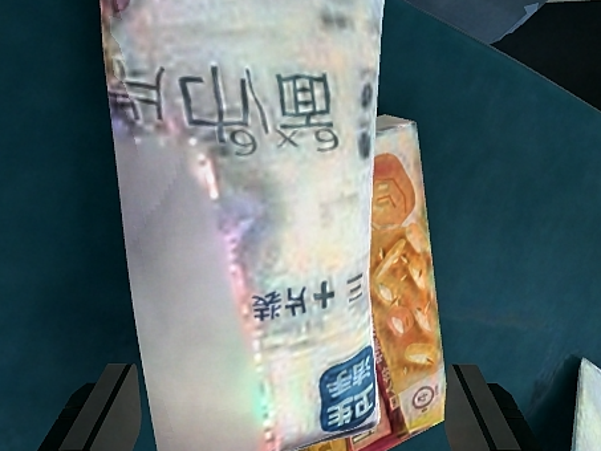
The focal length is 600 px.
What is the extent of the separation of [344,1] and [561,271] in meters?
0.218

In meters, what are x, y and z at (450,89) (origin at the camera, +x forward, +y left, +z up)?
(0.270, -0.068, 0.061)

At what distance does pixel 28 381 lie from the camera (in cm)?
22.9

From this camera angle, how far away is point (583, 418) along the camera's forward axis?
34.5 centimetres

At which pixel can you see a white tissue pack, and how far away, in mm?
[266,135], 185 mm

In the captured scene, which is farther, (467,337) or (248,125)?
(467,337)

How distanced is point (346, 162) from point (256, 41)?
0.159 ft

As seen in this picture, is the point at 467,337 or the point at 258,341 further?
the point at 467,337

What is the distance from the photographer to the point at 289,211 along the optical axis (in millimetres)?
192

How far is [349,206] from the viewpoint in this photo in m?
0.202

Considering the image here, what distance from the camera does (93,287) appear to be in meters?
0.229

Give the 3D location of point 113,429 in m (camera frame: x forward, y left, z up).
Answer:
(0.144, 0.045, -0.049)

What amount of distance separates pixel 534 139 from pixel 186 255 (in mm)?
197

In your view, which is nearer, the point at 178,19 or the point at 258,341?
the point at 178,19

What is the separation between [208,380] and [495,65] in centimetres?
19.0

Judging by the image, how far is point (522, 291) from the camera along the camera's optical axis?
32.8cm

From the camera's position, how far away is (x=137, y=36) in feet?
0.573

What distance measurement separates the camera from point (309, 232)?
0.643ft
